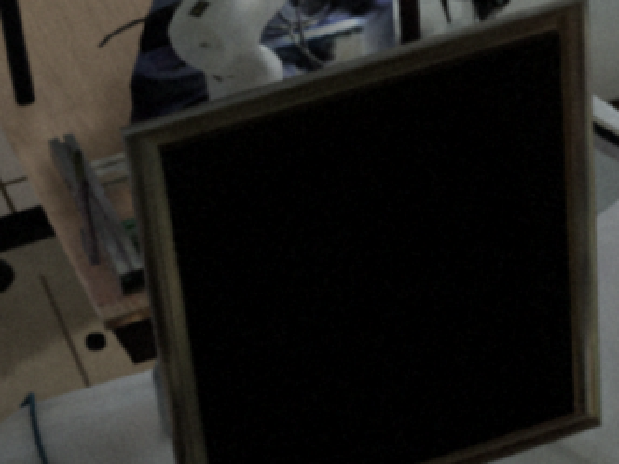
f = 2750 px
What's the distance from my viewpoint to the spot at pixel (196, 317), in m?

Its depth is about 2.74 m.

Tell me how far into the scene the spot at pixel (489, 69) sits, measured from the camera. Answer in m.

Around 2.70 m.

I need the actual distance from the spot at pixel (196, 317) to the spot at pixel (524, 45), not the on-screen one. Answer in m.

It comes to 0.42 m.

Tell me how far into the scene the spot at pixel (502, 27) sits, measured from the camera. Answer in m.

Roughly 2.69 m.

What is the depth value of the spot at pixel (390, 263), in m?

About 2.80 m from the camera.

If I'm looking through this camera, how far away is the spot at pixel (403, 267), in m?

Approximately 2.80 m.

